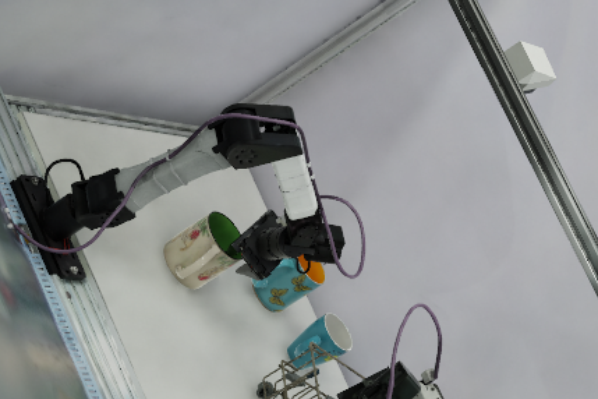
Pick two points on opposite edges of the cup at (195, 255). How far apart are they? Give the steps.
Physical size ≈ 14.9 cm
Opposite edges: (171, 272), (236, 228)
Size in the image = √((236 - 171)² + (272 - 228)²) = 78 px
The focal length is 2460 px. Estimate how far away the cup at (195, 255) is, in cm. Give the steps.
Depth = focal length × physical size / size in the image = 2460 × 14.9 / 78 = 469.9 cm
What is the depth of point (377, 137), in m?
4.789
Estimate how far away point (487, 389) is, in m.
4.666
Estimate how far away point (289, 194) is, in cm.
419.4
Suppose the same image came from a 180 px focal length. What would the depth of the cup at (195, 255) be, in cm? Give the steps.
Depth = focal length × physical size / size in the image = 180 × 14.9 / 78 = 34.4 cm
